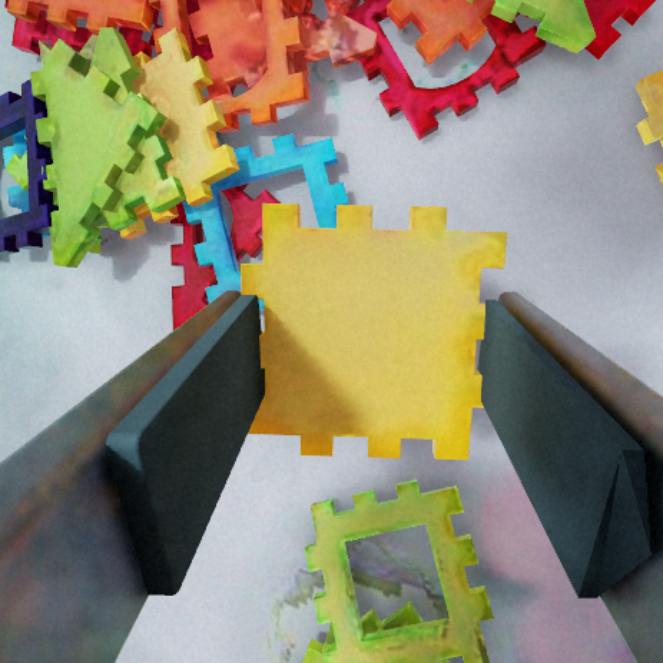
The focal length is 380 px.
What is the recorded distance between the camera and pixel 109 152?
11.4 cm

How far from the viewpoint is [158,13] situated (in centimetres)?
12.9

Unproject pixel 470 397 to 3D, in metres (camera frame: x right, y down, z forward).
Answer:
(0.028, 0.013, 0.076)

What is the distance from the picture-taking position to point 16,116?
12.6 cm

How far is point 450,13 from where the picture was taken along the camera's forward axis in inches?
4.21

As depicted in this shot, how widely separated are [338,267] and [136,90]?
0.330ft

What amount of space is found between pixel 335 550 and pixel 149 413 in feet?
0.338

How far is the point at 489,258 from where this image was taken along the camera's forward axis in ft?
0.230

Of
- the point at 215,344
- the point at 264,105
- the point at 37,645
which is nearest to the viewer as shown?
the point at 37,645

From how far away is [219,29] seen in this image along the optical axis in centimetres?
11.7

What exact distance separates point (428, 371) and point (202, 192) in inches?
3.38

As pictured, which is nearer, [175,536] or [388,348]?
[175,536]

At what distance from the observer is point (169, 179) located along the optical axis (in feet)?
0.377

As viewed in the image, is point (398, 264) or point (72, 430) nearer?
point (72, 430)

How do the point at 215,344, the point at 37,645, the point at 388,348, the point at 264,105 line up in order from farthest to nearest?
1. the point at 264,105
2. the point at 388,348
3. the point at 215,344
4. the point at 37,645

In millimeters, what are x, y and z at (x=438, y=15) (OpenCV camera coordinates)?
(33, -95, 107)

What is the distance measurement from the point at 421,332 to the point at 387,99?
0.277 ft

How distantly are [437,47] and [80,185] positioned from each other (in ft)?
0.374

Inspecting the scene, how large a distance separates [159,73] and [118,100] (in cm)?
1.5

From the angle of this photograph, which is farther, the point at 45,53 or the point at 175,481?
the point at 45,53

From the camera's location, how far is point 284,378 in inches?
3.10

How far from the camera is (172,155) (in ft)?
0.388

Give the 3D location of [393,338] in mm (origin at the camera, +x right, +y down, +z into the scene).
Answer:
(13, 1, 75)
